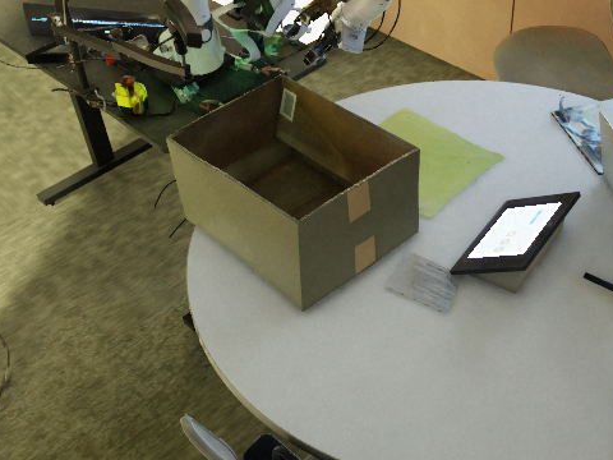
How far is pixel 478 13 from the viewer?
3551mm

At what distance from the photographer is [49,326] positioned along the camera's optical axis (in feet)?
9.24

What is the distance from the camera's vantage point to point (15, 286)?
2.97 m

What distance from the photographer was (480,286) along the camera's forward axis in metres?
1.81

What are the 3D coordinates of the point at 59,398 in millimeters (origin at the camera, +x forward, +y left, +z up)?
(2586, 771, -525)

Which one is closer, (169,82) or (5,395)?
(169,82)

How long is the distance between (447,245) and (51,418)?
1381 mm

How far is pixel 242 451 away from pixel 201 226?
0.75 meters

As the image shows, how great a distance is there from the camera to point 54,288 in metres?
2.95

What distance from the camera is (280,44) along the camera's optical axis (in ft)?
8.19

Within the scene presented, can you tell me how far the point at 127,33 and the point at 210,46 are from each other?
406 mm

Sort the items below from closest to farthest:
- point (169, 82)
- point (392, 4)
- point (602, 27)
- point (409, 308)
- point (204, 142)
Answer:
point (409, 308) < point (204, 142) < point (169, 82) < point (602, 27) < point (392, 4)

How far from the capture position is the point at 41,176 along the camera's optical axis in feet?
11.30

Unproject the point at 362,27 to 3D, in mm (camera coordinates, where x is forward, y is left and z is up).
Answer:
(2017, -138, 501)

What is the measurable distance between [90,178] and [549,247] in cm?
205.8

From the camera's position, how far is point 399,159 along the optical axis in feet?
5.73

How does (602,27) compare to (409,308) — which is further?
(602,27)
